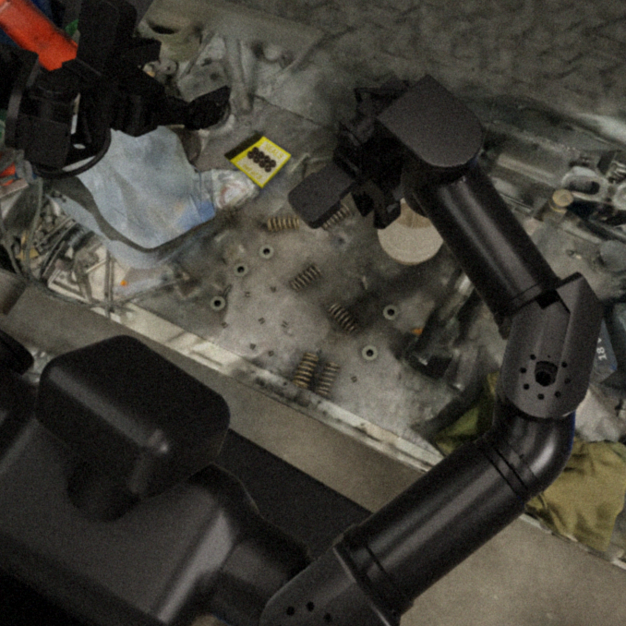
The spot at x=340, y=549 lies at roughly 0.66 m from the camera.
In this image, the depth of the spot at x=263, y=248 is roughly 1.27 m.
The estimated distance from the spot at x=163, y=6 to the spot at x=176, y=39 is 0.08 m.
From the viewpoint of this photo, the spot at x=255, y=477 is 1.87 m away.
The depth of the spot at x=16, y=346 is 0.82 m.
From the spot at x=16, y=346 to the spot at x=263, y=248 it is 0.52 m.
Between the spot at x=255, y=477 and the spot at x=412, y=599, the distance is 1.21 m.
